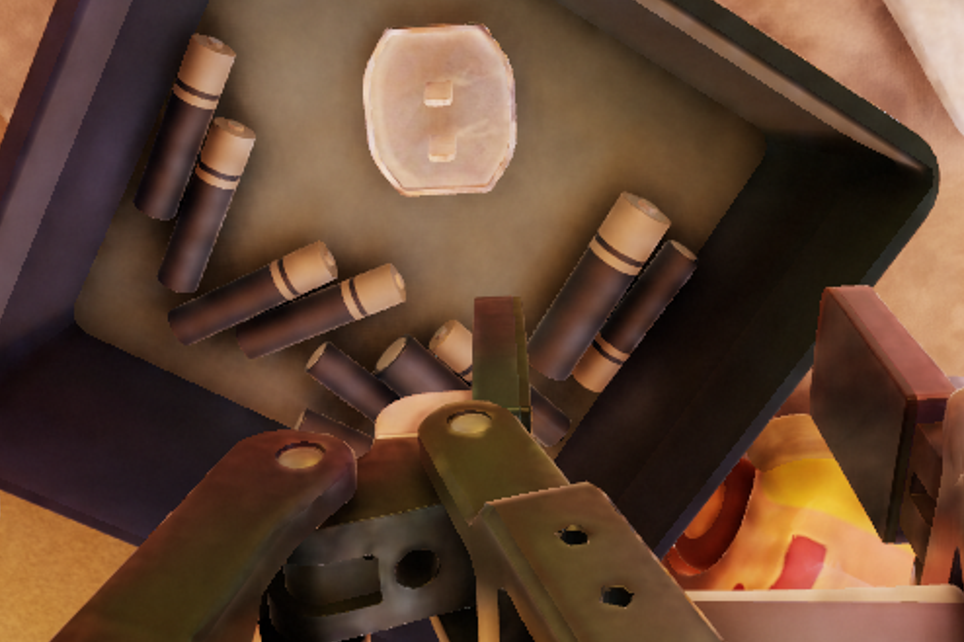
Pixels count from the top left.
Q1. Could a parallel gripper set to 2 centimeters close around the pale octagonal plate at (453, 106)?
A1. no

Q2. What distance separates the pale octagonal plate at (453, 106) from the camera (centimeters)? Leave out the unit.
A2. 27.0

